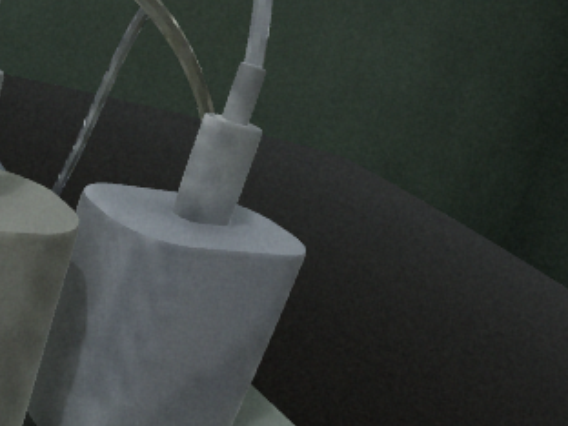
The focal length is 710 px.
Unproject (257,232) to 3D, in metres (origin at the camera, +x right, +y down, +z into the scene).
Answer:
(-0.005, 0.003, 0.129)

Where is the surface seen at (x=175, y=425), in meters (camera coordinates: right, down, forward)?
(-0.019, 0.038, 0.123)

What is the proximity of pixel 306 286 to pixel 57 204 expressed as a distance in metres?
0.280

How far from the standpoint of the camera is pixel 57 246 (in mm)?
92

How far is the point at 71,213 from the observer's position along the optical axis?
100mm

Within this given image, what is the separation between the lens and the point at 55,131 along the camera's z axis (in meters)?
0.500

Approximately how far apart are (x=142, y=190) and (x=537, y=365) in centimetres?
34.5

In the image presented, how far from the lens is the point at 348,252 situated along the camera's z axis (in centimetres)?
48.0

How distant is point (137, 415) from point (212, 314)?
0.071ft

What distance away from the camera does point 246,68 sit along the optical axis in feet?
0.382

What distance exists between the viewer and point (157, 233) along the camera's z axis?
0.350 feet

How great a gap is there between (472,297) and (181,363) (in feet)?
1.350

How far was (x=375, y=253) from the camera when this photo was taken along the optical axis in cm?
50.6

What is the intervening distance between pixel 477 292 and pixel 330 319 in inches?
8.60

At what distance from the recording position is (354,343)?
323mm

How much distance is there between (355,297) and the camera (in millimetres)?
390

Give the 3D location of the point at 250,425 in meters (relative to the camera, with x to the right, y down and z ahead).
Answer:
(-0.006, 0.045, 0.148)
